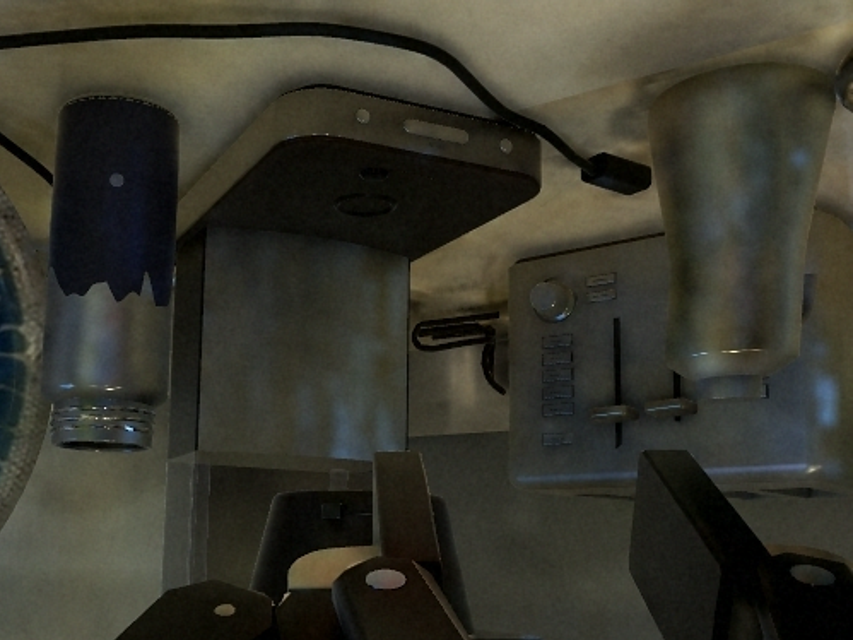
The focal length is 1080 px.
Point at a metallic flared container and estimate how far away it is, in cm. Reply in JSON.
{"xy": [737, 219], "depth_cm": 56.4}
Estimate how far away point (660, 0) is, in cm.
50.6
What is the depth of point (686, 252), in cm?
58.3
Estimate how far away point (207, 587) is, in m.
0.12
